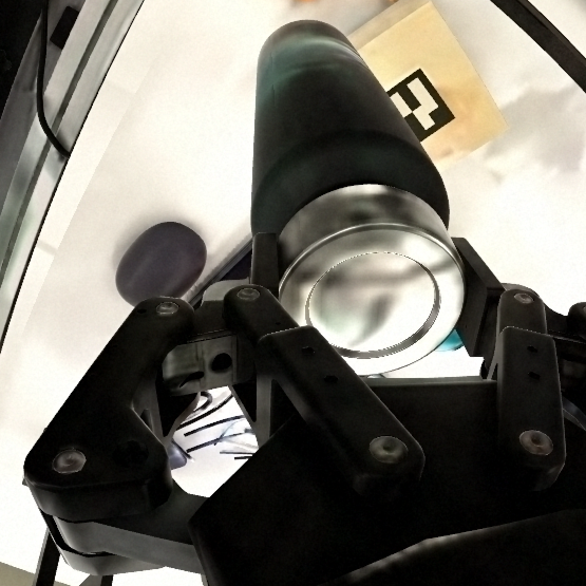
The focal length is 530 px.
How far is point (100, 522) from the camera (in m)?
0.08
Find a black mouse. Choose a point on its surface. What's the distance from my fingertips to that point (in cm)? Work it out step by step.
Where the fingertips would meet: at (358, 255), depth ≈ 17.1 cm
Black mouse: at (150, 261), depth ≈ 52.9 cm
Ahead = object depth − fingertip depth = 52.9 − 17.1 = 35.8 cm
Right of the fingertips ≈ -14.3 cm
Down from the fingertips ≈ -3.5 cm
Distance = √(ahead² + right² + down²) = √(35.8² + (-14.3)² + (-3.5)²) = 38.7 cm
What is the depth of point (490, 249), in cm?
55.4
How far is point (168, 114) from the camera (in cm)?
46.5
